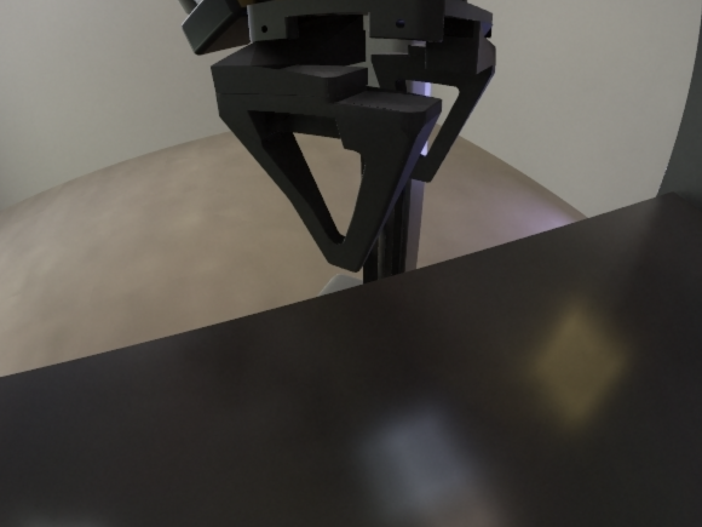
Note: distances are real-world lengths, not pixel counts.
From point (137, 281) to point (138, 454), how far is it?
151.4 centimetres

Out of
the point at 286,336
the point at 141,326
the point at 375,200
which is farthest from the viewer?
the point at 141,326

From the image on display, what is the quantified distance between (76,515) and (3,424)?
0.110 m

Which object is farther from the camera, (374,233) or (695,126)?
(695,126)

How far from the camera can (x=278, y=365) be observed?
0.669 ft

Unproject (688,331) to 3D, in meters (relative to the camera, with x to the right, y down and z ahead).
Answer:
(0.280, 0.055, 0.195)

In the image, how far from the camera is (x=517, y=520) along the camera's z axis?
0.124 meters

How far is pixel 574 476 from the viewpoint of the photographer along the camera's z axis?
5.34 inches

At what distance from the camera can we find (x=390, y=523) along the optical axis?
13.1 cm

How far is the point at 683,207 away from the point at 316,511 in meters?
0.578

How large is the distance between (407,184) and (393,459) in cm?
53.4

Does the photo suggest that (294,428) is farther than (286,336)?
No

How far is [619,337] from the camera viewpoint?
20.2cm

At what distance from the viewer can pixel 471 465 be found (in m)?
0.150

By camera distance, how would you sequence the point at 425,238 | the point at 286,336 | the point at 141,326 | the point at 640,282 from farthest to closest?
the point at 425,238
the point at 141,326
the point at 640,282
the point at 286,336

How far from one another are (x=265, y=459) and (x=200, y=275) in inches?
55.19

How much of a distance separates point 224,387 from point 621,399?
0.247 meters

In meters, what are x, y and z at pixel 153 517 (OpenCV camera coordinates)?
(-0.100, 0.128, 0.126)

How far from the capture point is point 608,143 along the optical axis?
142.1cm

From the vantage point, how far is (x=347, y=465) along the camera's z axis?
0.155 m

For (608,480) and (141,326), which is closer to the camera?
(608,480)

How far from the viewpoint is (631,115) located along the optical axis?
123.1cm

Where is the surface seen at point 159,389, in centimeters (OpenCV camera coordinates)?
(-11.9, 7.8, 18.8)
